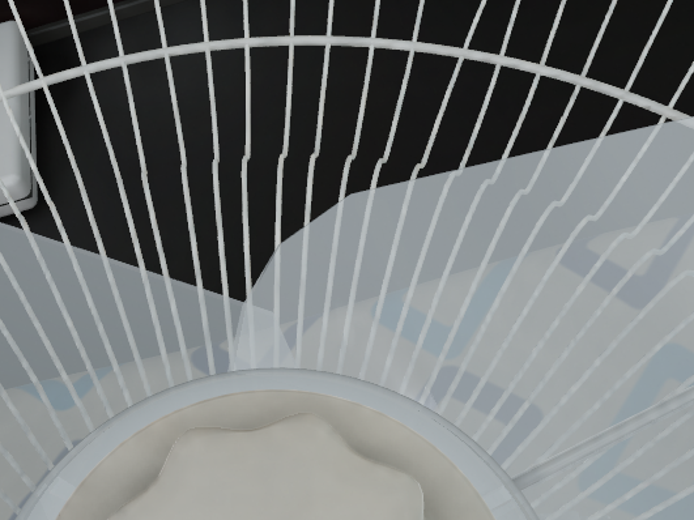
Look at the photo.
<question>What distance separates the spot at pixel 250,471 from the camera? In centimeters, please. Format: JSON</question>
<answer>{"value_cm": 13.2}</answer>
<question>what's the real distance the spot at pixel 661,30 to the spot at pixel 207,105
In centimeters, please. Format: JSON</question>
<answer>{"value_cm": 24.2}</answer>
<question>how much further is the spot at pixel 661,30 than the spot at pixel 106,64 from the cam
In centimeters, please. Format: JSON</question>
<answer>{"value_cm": 32.0}</answer>
